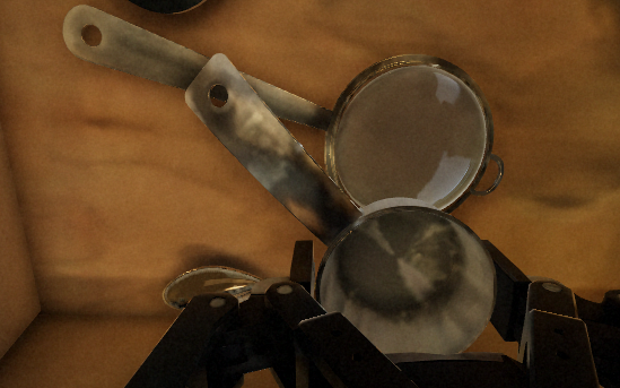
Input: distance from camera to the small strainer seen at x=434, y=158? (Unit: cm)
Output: 15.3 cm
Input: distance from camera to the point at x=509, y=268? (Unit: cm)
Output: 13.3 cm
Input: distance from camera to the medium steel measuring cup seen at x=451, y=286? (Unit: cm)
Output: 16.7 cm
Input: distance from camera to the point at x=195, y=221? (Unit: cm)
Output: 18.5 cm
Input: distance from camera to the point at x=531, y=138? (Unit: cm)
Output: 18.0 cm
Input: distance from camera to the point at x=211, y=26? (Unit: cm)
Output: 15.6 cm
